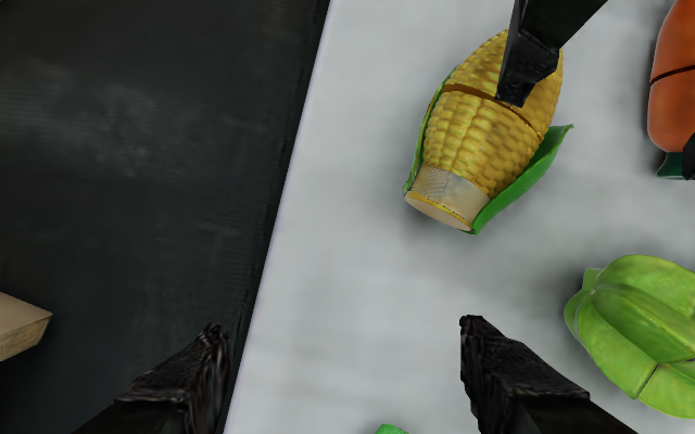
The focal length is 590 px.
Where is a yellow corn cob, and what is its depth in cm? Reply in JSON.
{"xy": [453, 191], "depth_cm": 19.4}
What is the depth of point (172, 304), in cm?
22.6
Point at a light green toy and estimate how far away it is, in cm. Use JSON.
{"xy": [653, 308], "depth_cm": 19.8}
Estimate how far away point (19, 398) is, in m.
0.219
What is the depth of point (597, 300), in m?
0.210
